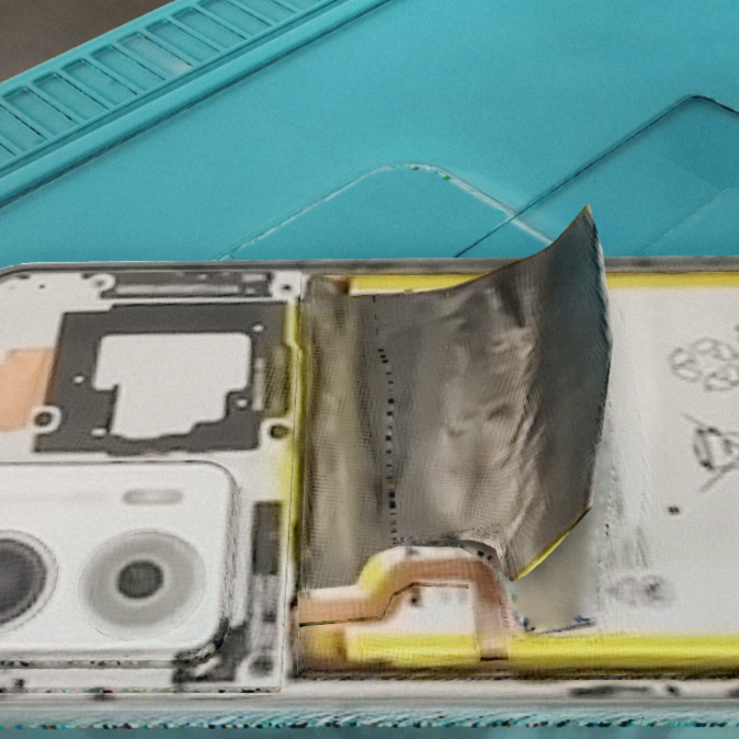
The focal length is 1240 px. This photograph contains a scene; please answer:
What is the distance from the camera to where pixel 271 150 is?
0.710 feet

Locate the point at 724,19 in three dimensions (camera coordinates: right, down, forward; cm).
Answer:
(6.9, -6.8, 24.5)

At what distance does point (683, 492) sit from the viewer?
15.0 cm

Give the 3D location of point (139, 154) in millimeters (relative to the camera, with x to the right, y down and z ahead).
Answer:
(-40, -38, 216)

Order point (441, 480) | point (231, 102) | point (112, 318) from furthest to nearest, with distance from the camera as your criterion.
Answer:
point (231, 102)
point (112, 318)
point (441, 480)

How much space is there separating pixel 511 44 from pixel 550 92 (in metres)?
0.02

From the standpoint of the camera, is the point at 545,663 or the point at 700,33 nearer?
the point at 545,663

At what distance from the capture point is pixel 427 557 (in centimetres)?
14.3

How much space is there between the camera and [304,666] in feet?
0.44

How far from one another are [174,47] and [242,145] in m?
0.04

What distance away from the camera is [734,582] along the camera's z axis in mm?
141

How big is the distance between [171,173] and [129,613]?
9.7cm

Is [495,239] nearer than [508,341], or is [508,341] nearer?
[508,341]

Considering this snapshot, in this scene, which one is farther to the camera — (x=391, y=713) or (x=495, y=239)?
(x=495, y=239)

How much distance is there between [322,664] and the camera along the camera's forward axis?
13.4 centimetres

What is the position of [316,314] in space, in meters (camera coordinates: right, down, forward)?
(-0.007, -0.008, 0.173)

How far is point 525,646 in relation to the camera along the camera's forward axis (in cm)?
13.6

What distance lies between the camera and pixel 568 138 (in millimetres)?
218

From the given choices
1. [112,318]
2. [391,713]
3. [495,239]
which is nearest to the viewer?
[391,713]

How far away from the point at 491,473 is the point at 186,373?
0.04m

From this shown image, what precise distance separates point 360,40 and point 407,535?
127 millimetres

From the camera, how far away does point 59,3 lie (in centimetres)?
25.9

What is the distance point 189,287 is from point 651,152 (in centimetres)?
8.8
